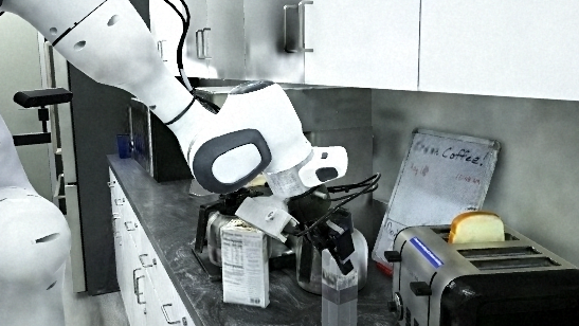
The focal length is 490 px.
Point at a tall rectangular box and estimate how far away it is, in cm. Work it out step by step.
Position in the image: (243, 278)
Edge pixels: (222, 264), (268, 263)
Size in pixels = sqrt((268 - 222)**2 + (264 - 263)**2) = 46 px
Physical size ~ 10.0 cm
Depth = focal length * physical size / size in pixels = 490 * 10.0 / 46 = 106.5 cm
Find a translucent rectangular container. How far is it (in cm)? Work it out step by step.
Position in the image: (340, 304)
Edge pixels: (322, 295), (357, 295)
Size in pixels = 357 - 322 = 35 px
Physical size ~ 6.2 cm
Depth = focal length * physical size / size in pixels = 490 * 6.2 / 35 = 86.8 cm
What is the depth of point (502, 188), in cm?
103.7
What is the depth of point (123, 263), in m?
2.50
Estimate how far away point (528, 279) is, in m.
0.72
